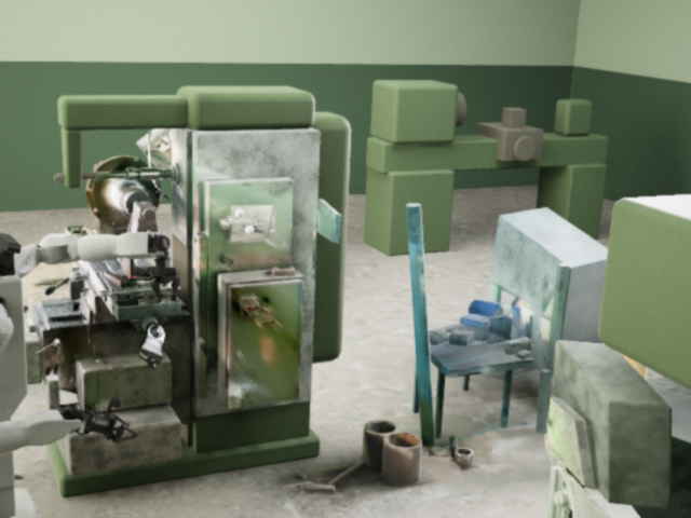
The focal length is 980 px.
Compute the depth of the large rusty steel tube seen at (396, 457) in camera coordinates.
4.45 meters.

In the actual world, the green cabinet door seen at (276, 338) is how far from the point at (42, 453)?
1.34 meters.

Guess how far the green cabinet door seen at (276, 338) is from the lens.
4.22 meters.

Guess how far the electrical cabinet seen at (235, 281) is from the lens.
4.11 meters.

